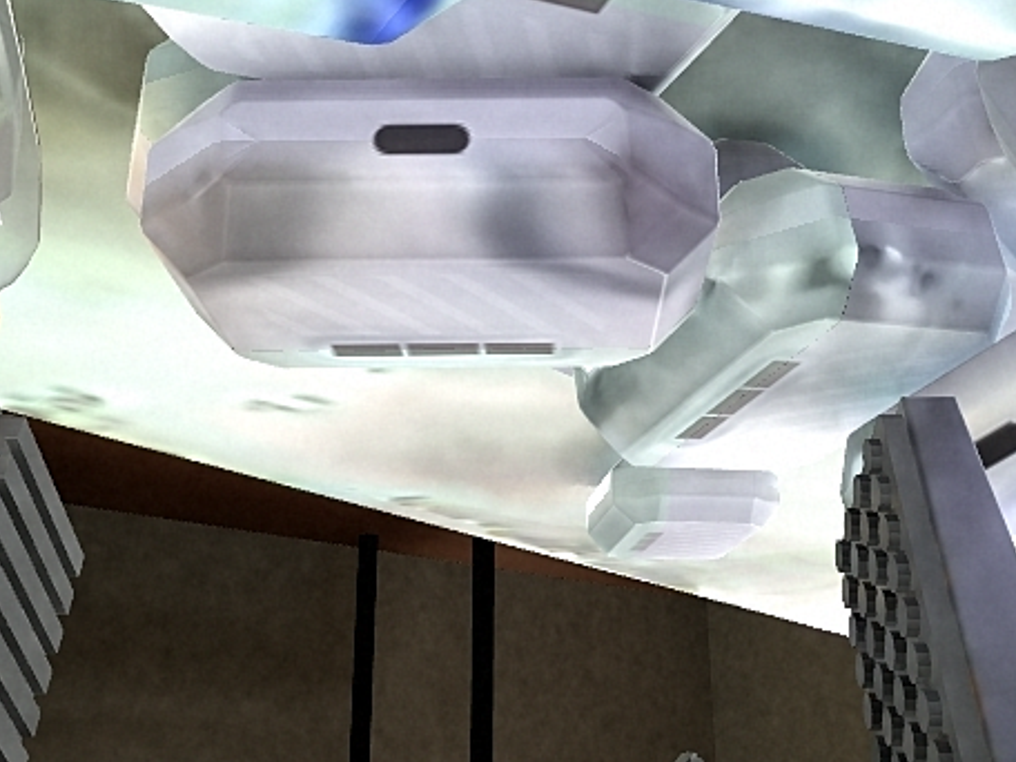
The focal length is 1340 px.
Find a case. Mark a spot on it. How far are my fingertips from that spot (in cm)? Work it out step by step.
Where the fingertips would meet: pixel (456, 413), depth: about 13.1 cm
Case: pixel (346, 255), depth: about 12.8 cm
Ahead = object depth - fingertip depth = 12.8 - 13.1 = -0.3 cm
Right of the fingertips: about -1.0 cm
Down from the fingertips: about -1.5 cm
Distance = sqrt(ahead^2 + right^2 + down^2) = sqrt((-0.3)^2 + (-1.0)^2 + (-1.5)^2) = 1.8 cm
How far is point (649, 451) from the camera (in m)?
0.183
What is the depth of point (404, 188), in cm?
12.6
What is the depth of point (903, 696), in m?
0.106
